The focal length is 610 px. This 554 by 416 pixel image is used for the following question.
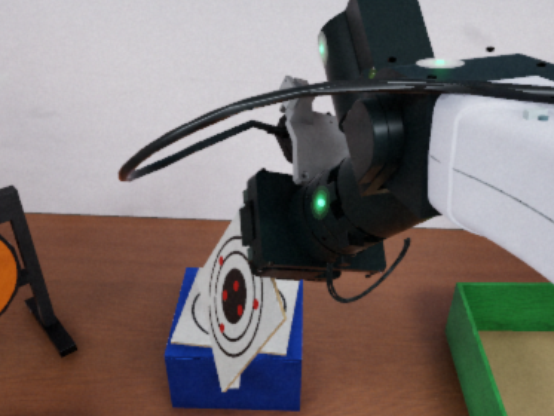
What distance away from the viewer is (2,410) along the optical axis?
0.663 metres

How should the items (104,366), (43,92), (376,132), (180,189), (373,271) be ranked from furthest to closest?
(180,189) > (43,92) > (104,366) > (373,271) > (376,132)

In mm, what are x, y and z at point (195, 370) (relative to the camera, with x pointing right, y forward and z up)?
(-84, 629, -169)

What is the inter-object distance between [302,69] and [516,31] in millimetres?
273

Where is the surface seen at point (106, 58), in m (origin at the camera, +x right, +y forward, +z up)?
(-0.224, 0.824, 0.195)

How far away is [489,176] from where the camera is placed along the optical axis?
217mm

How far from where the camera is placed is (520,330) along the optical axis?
75.2 cm

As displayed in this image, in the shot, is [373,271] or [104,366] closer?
[373,271]

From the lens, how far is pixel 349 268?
1.372ft

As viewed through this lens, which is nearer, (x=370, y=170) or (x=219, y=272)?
(x=370, y=170)

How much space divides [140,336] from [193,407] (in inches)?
5.26

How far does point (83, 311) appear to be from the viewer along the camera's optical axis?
791mm

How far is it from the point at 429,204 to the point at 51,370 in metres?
0.588

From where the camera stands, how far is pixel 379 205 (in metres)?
0.338

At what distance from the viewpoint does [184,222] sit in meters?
0.955

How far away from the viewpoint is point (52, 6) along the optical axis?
79.0 centimetres

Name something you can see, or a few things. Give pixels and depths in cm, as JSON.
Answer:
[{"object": "blue box", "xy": [278, 388], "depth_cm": 64.0}]

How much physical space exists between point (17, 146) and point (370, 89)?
78.4 cm
